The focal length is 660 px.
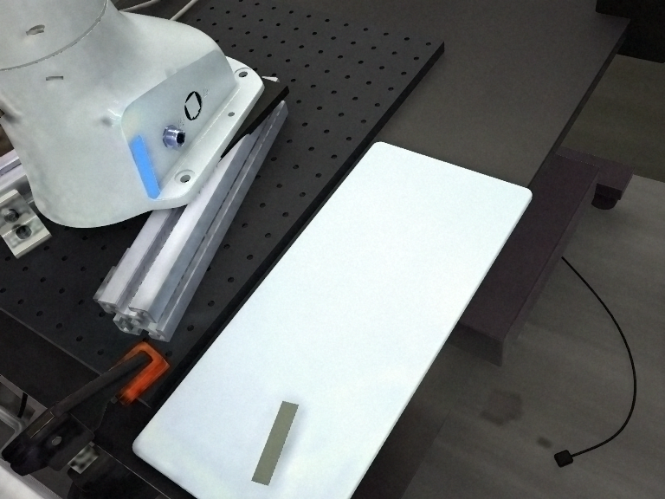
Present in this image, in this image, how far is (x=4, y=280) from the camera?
574 mm

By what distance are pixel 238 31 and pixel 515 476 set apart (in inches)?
32.83

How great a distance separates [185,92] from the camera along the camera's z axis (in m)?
0.528

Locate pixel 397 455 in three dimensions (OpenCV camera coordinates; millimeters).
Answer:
(102, 326, 1044)

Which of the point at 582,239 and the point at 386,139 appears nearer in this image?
the point at 386,139

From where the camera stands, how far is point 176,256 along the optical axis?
49.5 centimetres

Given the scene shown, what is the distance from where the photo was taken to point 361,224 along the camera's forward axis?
21.70 inches

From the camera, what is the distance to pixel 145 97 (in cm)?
48.6

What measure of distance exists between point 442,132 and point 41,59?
0.344m

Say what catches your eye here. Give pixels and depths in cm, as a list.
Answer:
- white rectangular slab (370, 278): 51.6 cm

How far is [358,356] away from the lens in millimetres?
475

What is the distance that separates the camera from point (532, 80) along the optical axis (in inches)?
24.99

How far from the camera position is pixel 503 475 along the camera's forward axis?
1113 mm

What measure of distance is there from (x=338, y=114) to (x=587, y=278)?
0.866 meters

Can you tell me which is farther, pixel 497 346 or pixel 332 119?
pixel 497 346

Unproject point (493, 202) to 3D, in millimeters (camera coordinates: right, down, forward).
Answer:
(133, -39, 542)

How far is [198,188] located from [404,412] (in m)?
0.678

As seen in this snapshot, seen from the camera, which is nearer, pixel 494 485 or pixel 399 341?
pixel 399 341
